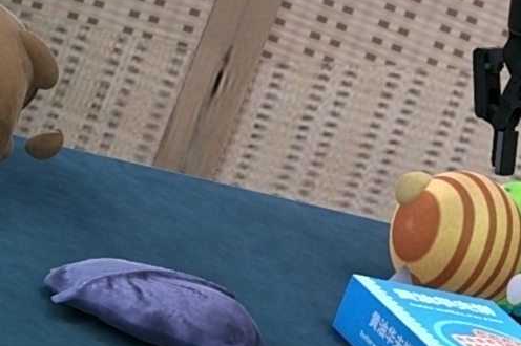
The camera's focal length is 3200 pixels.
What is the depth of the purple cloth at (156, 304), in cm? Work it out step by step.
True size ≈ 15.9 cm
Edges: (53, 269), (263, 340)
Size in pixels = √((263 - 53)² + (340 - 269)²) = 222 px
Depth = focal length · true size / size in pixels = 3200 · 15.9 / 222 = 229.2 cm
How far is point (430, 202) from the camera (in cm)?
257.9
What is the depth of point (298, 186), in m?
3.391
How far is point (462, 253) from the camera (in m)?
2.581
